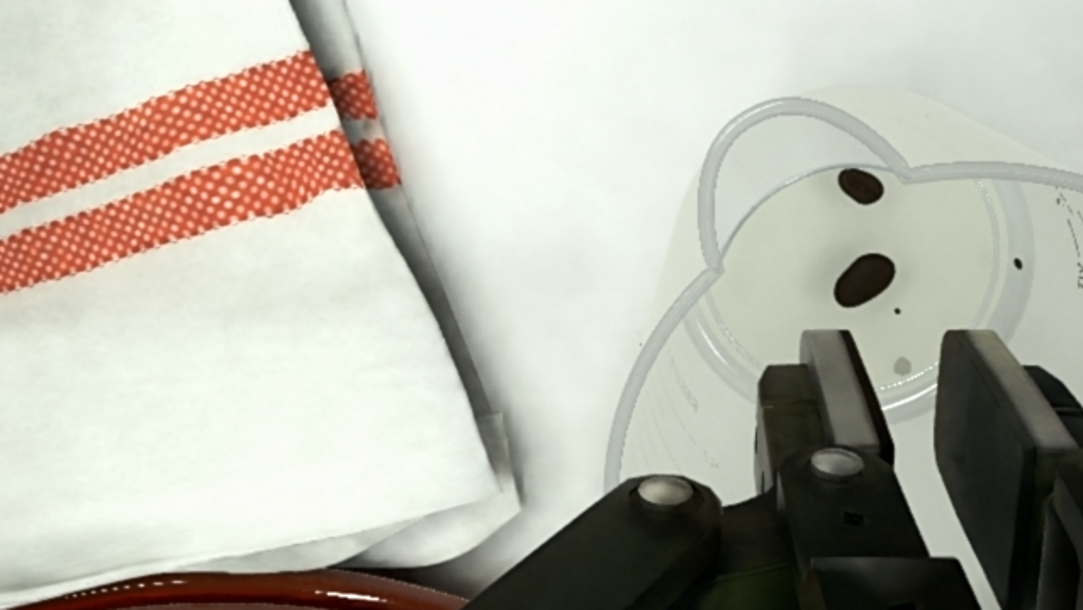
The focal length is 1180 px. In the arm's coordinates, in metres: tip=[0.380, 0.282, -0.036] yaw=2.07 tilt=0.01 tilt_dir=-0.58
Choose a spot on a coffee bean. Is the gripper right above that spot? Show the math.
Coffee bean: at (854, 284)
Spot straight below the gripper: (838, 266)
Offset right in the picture ≈ 0.003 m
Offset up in the picture ≈ -0.001 m
Picture right, in the arm's axes = (cos(yaw), sin(yaw)) = (cos(2.07), sin(2.07)) = (-0.479, 0.878)
Picture up, in the arm's axes = (-sin(yaw), cos(yaw)) = (-0.878, -0.479)
Move = offset right * picture right + offset up * picture up = 0.003 * (-0.479, 0.878) + (-0.001) * (-0.878, -0.479) = (-0.001, 0.003) m
New position = tip + move = (0.380, 0.282) + (-0.001, 0.003) = (0.379, 0.285) m
Length of the move = sqrt((-0.001)^2 + 0.003^2) = 0.003 m
Lined up (within 0.02 m)? 0.003 < 0.02, so yes
